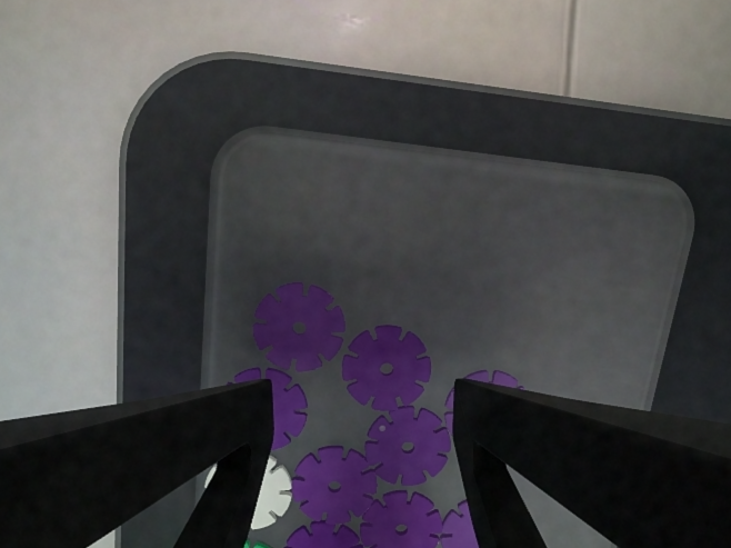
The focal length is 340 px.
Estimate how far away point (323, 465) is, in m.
0.130
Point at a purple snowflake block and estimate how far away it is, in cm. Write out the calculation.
Location: (408, 538)
Endpoints: (360, 527), (442, 527)
Span in pixels = 442 − 360 = 82 px
Physical span ≈ 3.2 cm
Depth = focal length × physical span / span in pixels = 340 × 3.2 / 82 = 13.3 cm
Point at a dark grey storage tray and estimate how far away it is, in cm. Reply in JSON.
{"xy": [582, 305], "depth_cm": 12.7}
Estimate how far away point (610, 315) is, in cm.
12.8
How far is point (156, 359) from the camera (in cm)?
10.1
